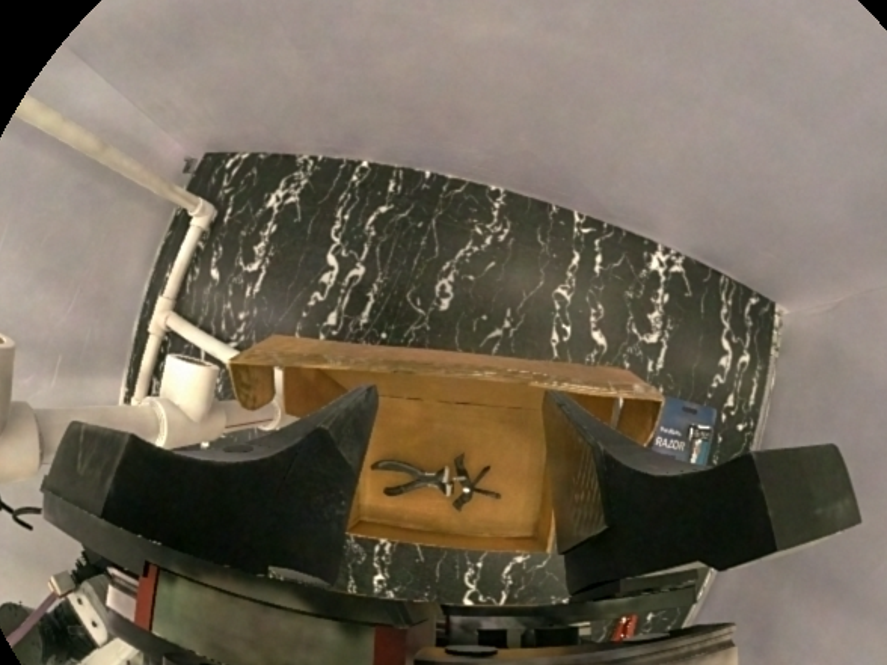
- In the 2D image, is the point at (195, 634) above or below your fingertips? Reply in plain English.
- In the 2D image, the point at (195, 634) is below the fingertips.
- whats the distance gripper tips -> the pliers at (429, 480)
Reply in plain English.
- From the end effector fingertips to the pliers it is 13.9 in.
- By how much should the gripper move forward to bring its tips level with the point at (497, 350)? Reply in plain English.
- The gripper's remaining advance to be level with the point at (497, 350) is 9.0 in.
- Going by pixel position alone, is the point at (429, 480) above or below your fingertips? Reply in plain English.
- In the picture, the point at (429, 480) is below the fingertips.
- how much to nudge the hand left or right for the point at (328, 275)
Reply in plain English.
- In the left-right direction, the point at (328, 275) is displaced from the claw by 8.5 in left.
